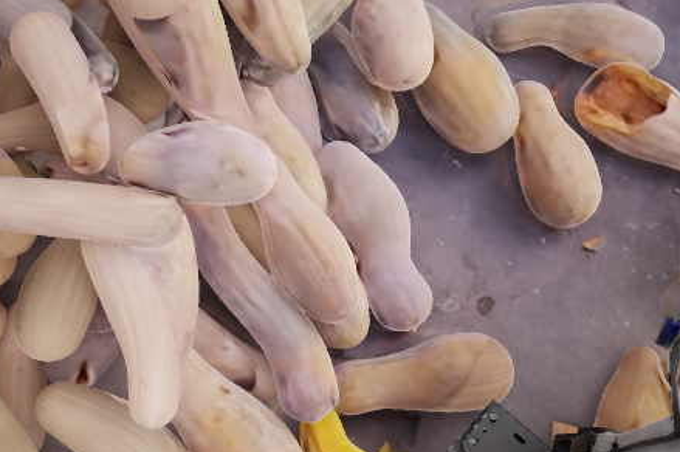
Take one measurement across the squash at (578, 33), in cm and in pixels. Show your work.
Real size ≈ 32.3 cm
Opposite edges: (485, 28), (664, 39)
Apparent size = √((664 - 485)² + (39 - 28)²) = 179 px
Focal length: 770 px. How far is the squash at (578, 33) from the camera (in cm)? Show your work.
Distance from the camera = focal length · real size / apparent size = 770 · 32.3 / 179 = 138.9 cm
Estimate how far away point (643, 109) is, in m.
1.371
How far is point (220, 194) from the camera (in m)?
1.037
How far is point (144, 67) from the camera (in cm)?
130.0
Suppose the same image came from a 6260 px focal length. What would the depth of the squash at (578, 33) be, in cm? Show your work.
Distance from the camera = focal length · real size / apparent size = 6260 · 32.3 / 179 = 1129.6 cm
